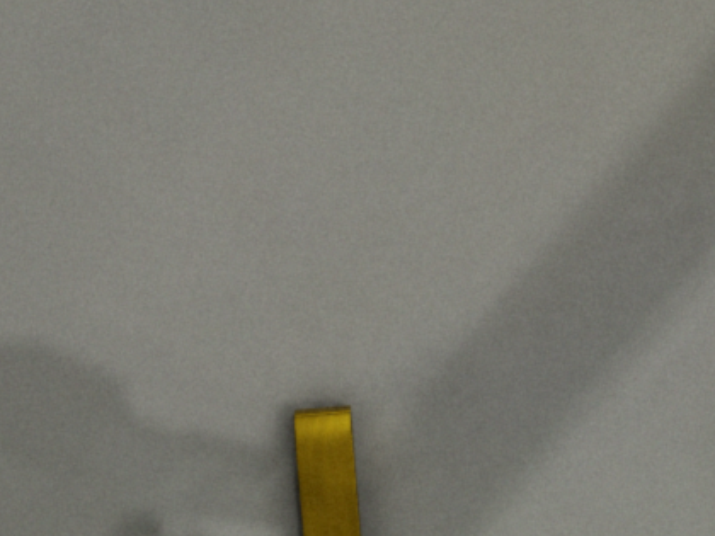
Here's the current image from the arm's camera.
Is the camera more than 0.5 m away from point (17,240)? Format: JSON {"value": false}
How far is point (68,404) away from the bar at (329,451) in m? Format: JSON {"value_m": 0.062}
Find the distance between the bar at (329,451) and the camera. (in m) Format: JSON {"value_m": 0.199}
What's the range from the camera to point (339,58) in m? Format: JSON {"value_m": 0.199}
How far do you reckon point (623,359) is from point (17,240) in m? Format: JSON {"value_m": 0.142}
